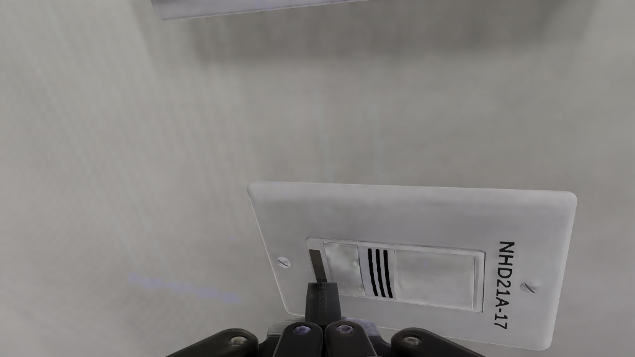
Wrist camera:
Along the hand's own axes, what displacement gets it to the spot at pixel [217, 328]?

Left 2.3 inches; down 1.9 inches; forward 2.9 inches

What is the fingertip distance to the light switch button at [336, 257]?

0.8 inches

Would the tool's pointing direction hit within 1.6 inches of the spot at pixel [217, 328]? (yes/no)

No

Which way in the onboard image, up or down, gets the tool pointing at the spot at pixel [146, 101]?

Up

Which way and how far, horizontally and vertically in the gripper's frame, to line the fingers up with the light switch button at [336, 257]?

Right 0.2 inches; up 0.7 inches

